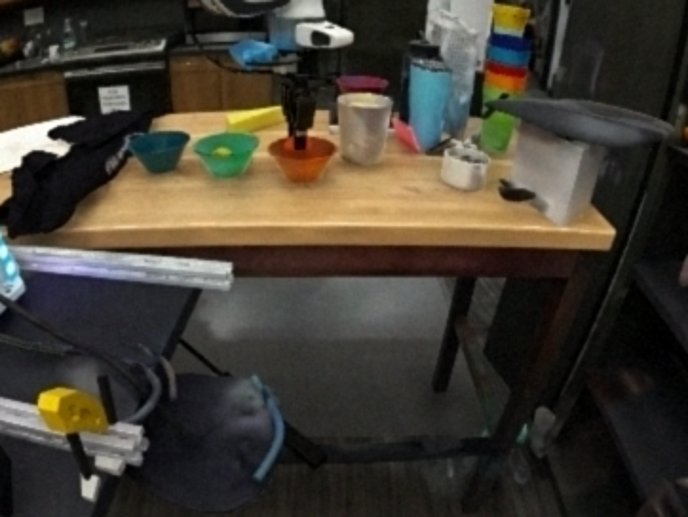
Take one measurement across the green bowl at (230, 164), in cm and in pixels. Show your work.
Physical span ~ 9.6 cm
Edges: (197, 155), (252, 155)
Span in the image = 252 - 197 = 55 px
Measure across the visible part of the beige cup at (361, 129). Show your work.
Physical span ~ 9.0 cm
Edges: (338, 129), (387, 129)
Span in the image = 387 - 338 = 49 px
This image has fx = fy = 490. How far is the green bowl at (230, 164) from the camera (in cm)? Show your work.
Distance = focal length * physical span / span in the image = 490 * 9.6 / 55 = 85.5 cm
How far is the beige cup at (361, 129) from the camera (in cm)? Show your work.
Distance = focal length * physical span / span in the image = 490 * 9.0 / 49 = 90.0 cm
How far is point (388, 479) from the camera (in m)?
1.503
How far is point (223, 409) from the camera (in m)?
0.510
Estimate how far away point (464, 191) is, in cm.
84.1
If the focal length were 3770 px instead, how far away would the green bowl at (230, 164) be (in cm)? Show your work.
Distance = focal length * physical span / span in the image = 3770 * 9.6 / 55 = 658.0 cm
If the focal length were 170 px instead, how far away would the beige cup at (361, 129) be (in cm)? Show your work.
Distance = focal length * physical span / span in the image = 170 * 9.0 / 49 = 31.2 cm
